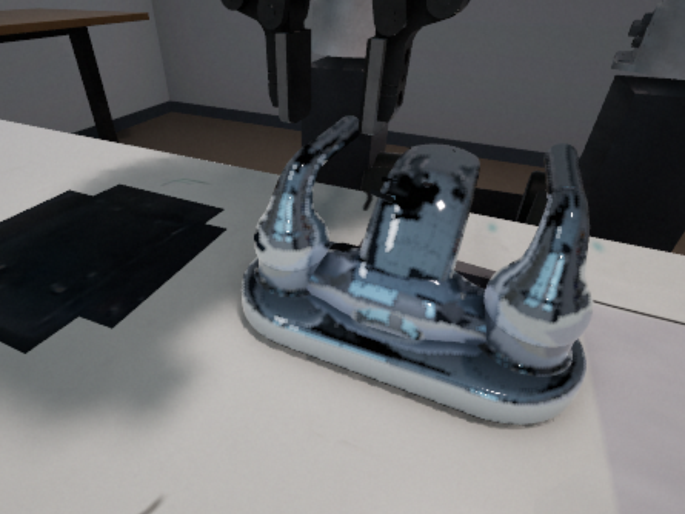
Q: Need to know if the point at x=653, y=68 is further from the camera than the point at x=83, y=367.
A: yes
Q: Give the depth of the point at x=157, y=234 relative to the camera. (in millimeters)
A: 227 mm
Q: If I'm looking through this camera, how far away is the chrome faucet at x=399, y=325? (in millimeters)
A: 155 mm
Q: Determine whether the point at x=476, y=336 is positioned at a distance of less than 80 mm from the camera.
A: no
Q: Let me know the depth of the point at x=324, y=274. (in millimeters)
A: 167 mm
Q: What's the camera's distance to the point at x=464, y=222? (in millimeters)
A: 162 mm
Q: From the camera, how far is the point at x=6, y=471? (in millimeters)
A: 113 mm
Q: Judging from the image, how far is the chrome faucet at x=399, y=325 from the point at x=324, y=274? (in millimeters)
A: 37 mm
